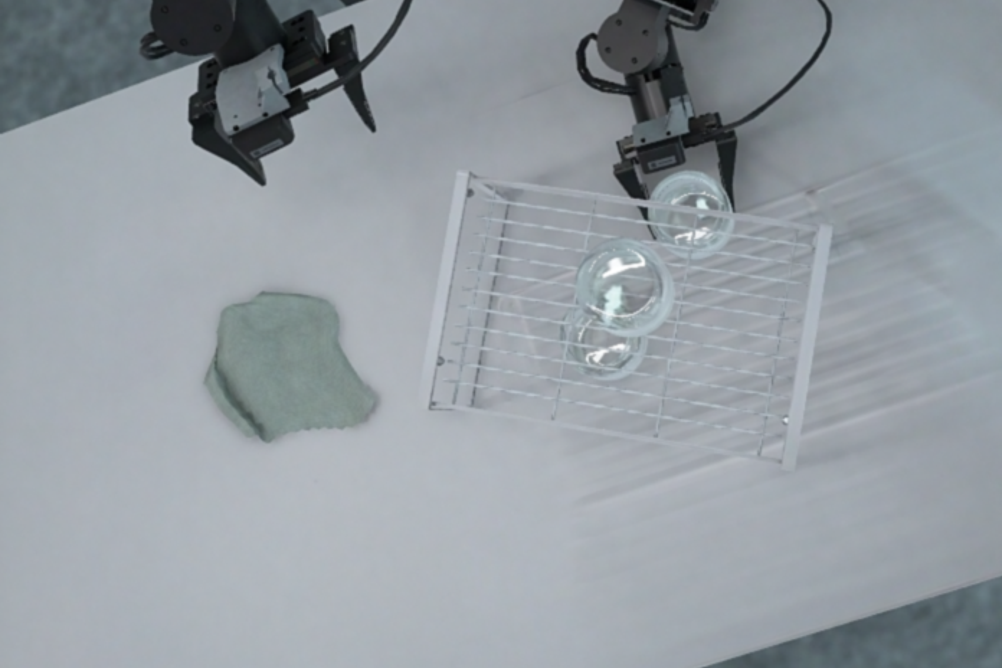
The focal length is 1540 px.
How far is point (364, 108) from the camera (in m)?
1.22
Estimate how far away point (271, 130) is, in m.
1.12
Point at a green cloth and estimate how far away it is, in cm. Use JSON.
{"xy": [267, 370], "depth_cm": 157.7}
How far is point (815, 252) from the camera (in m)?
1.34
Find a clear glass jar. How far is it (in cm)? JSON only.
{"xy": [621, 287], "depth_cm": 128.1}
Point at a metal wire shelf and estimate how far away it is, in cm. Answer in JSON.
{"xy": [789, 438], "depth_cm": 133.3}
